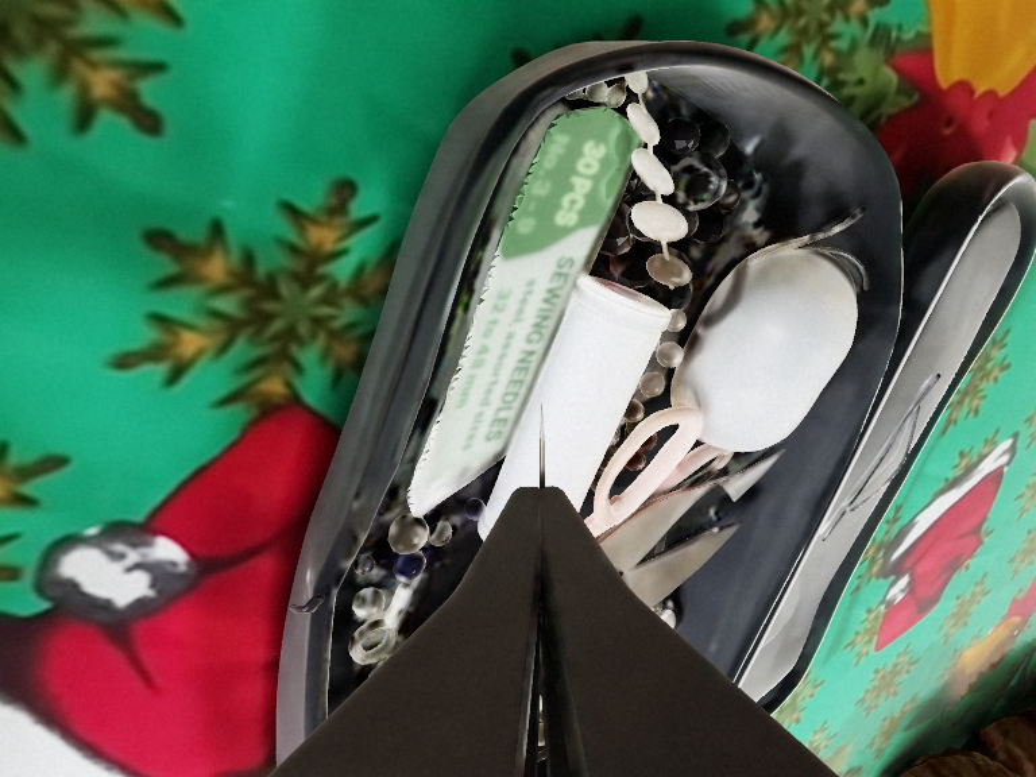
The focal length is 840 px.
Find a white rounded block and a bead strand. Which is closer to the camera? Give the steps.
White rounded block: pixel (757, 401), depth ≈ 17.9 cm
Bead strand: pixel (668, 223), depth ≈ 14.9 cm
Compare the depths: 14.9 < 17.9
Closer: bead strand
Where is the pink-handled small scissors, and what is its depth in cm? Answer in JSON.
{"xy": [660, 471], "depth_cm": 18.3}
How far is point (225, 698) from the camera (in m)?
0.17
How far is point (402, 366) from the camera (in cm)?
12.7
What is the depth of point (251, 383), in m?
0.14
